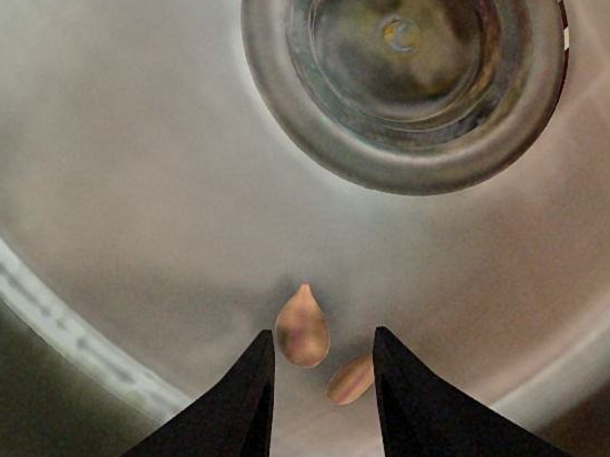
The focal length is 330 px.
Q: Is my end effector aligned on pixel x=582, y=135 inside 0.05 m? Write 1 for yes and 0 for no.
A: 0
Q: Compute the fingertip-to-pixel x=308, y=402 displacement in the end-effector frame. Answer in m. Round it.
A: left by 0.01 m, down by 0.05 m, forward by 0.01 m
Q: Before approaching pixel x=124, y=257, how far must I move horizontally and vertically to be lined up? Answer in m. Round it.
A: left by 0.07 m, up by 0.02 m
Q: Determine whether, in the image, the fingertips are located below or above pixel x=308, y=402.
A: above
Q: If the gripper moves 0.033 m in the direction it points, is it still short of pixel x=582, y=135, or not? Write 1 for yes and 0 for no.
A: 0
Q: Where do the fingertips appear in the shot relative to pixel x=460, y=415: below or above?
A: above
